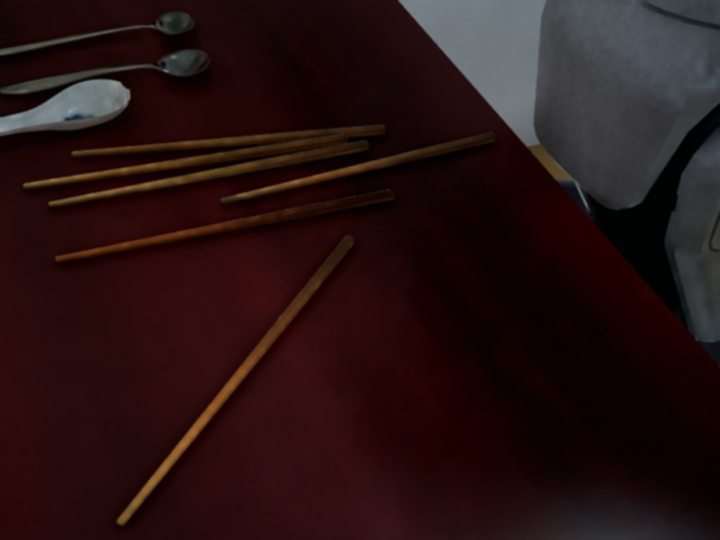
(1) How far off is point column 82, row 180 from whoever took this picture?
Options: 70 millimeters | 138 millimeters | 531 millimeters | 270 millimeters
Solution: 531 millimeters
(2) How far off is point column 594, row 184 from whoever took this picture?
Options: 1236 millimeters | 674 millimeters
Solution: 674 millimeters
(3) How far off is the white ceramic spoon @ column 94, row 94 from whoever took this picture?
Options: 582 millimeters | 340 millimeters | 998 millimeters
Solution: 582 millimeters
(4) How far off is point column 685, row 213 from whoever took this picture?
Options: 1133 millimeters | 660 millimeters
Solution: 660 millimeters
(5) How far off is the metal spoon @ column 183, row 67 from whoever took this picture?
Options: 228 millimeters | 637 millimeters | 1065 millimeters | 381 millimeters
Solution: 637 millimeters
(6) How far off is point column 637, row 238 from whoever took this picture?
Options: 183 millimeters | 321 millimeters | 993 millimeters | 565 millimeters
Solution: 993 millimeters
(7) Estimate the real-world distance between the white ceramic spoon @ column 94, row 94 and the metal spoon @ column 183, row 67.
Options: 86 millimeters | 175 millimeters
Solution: 86 millimeters
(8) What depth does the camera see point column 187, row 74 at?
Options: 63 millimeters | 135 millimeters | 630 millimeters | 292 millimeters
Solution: 630 millimeters
